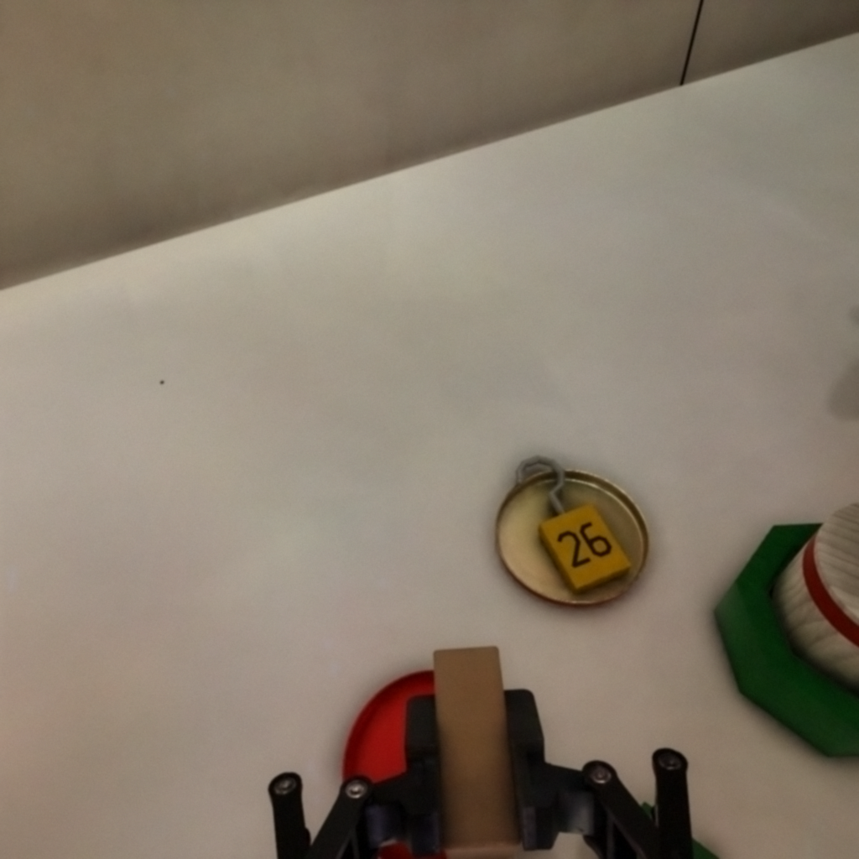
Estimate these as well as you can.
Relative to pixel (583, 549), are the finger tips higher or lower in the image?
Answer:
lower
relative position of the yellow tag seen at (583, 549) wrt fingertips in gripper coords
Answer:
5.4 cm right / 0.2 cm up / 9.8 cm forward
